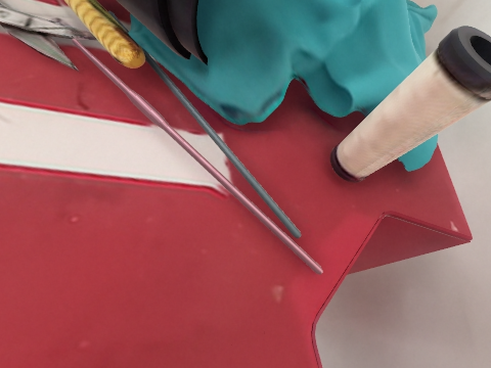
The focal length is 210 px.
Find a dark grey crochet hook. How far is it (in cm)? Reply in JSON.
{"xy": [189, 107], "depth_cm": 8.6}
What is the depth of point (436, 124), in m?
0.059
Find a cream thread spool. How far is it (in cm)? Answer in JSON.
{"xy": [467, 58], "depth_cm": 4.7}
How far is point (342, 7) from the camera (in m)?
0.087
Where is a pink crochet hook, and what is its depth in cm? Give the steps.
Position in the image: (208, 166)
Opposite edges: (71, 39), (323, 271)
Apparent span = sqrt((323 - 71)**2 + (271 - 39)**2) = 343 px
Physical span ~ 13.2 cm
Distance from the camera = focal length * physical span / apparent span = 210 * 13.2 / 343 = 8.1 cm
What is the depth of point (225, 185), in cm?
7.7
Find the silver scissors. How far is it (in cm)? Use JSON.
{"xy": [24, 30], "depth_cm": 7.9}
